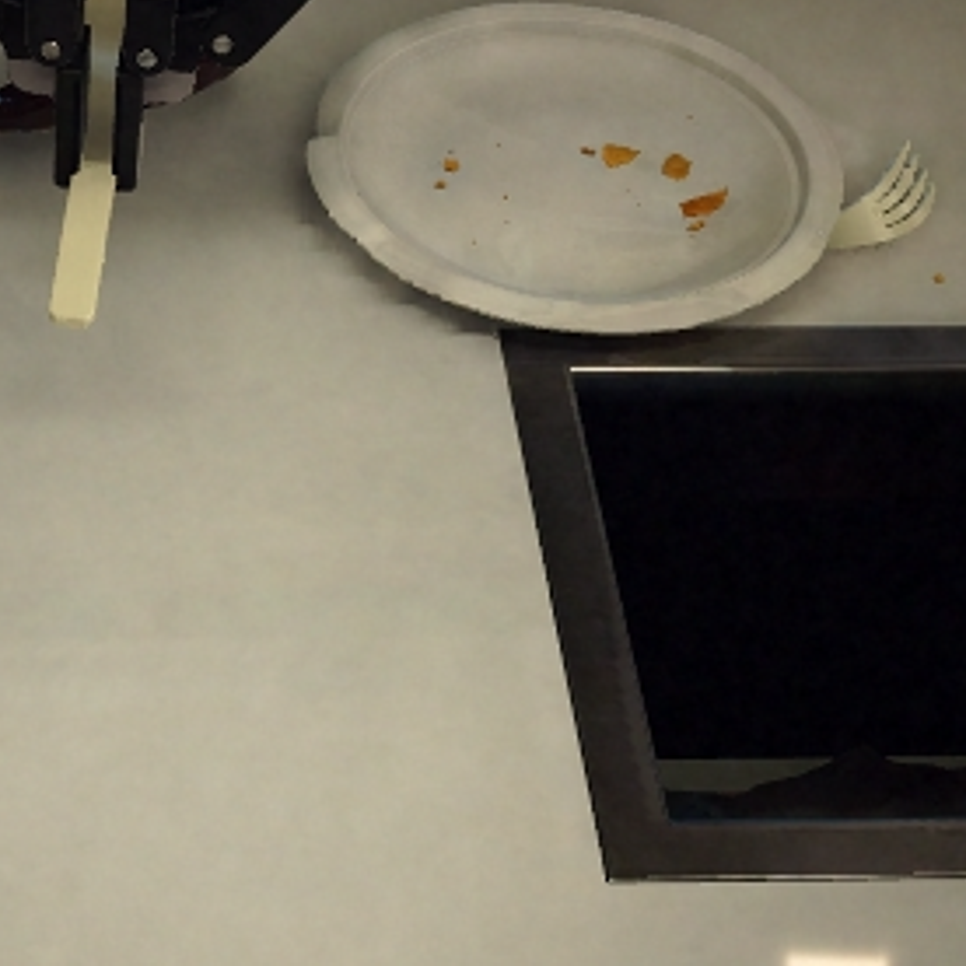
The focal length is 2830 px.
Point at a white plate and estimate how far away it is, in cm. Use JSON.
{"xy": [691, 222], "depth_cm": 79.7}
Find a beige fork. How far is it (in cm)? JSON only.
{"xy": [859, 222], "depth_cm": 79.1}
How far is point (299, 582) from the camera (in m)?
0.69
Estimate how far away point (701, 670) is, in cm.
110.6
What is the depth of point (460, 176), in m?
0.81
